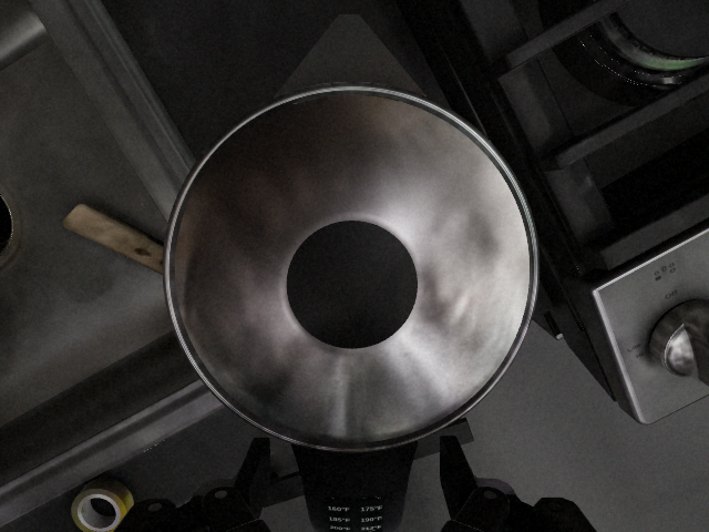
Measured from the camera, the utensil seen at (132, 239) sits behind pixel (486, 218) by 34 centimeters.
Between pixel (244, 150) and the silver kettle seen at (369, 327), the distance is 6 centimeters.
The distance between the camera and the silver kettle seen at (369, 327) comes out to 14 centimeters.
Measured from the camera, the closer of pixel (438, 257) and pixel (674, 182) is pixel (438, 257).
